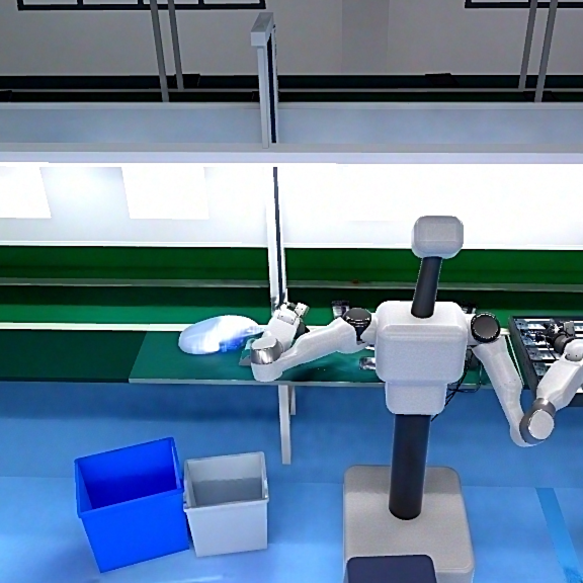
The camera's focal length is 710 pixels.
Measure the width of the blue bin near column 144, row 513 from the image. 0.39 metres
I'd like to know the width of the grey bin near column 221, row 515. 0.33 metres
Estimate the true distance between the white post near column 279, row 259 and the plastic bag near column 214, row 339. 0.42 metres
